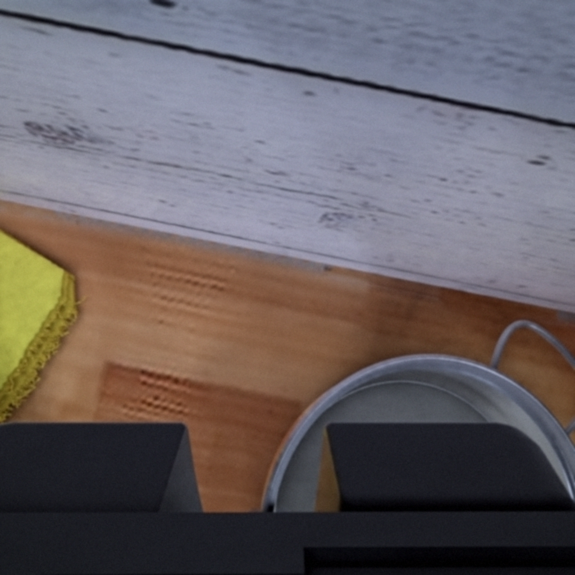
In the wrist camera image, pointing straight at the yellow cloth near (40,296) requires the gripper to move up.
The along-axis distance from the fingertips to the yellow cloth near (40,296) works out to 6.7cm.
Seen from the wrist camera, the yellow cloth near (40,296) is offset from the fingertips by 8.3cm to the left.
